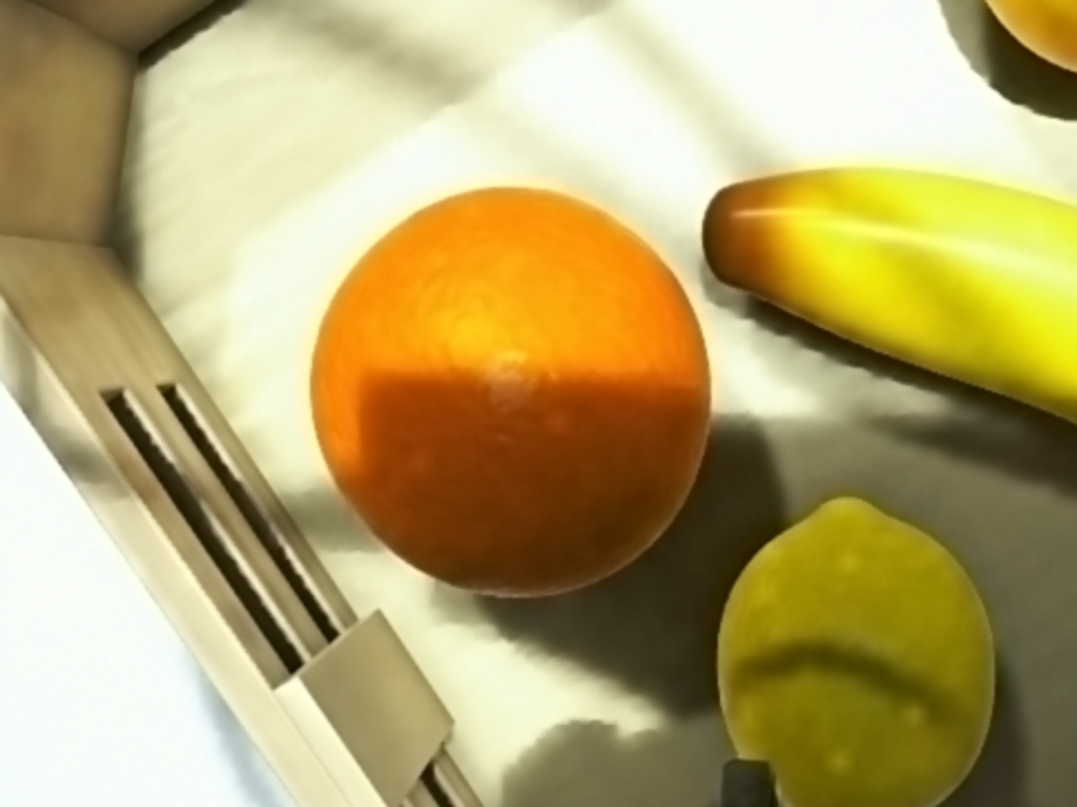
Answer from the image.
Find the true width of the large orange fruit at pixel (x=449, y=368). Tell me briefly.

Roughly 0.067 meters.

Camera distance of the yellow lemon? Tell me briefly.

It's roughly 0.194 meters from the lens.

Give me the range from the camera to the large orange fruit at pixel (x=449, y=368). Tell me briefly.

I'd estimate 0.170 meters.

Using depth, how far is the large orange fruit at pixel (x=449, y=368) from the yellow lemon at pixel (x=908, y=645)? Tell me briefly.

I'd say 0.089 meters.

